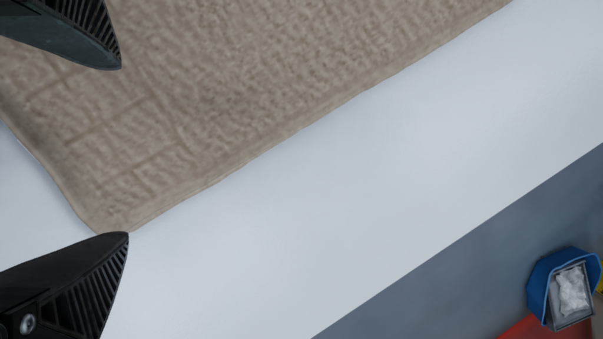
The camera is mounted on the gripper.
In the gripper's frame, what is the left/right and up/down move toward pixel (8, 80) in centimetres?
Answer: It needs 6.1 cm left and 3.2 cm up.
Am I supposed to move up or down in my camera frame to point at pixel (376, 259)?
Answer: Camera frame says down.
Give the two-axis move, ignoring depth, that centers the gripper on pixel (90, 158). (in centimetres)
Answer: Adjust 3.9 cm left and 0.4 cm down.
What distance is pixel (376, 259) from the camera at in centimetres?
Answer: Maybe 36.0 cm.
